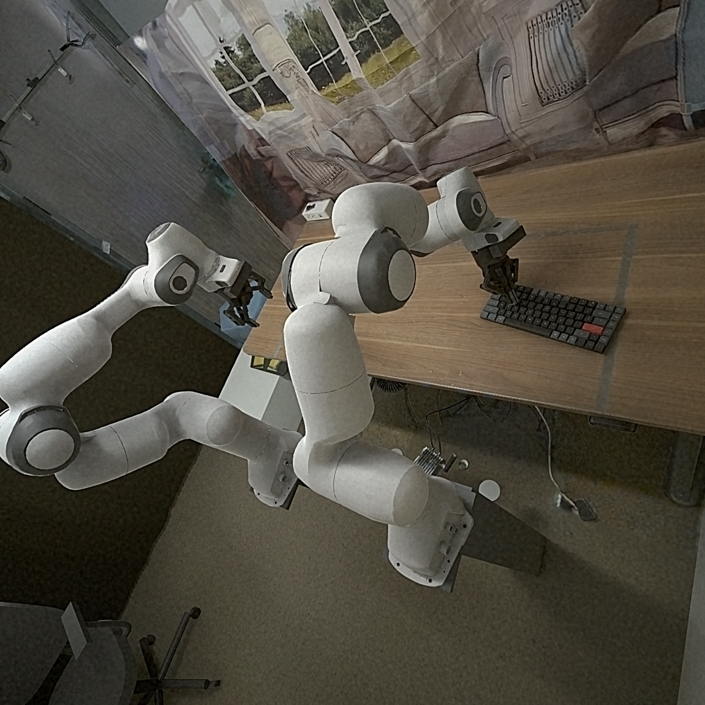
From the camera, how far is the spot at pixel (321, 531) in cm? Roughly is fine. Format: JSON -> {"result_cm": 204}
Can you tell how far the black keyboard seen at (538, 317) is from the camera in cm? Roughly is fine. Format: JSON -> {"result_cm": 97}
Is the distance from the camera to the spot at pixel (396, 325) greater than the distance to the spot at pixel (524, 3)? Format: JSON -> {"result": true}
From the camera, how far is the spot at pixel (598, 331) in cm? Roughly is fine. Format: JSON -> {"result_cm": 88}
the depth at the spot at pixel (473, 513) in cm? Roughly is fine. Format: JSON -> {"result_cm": 92}
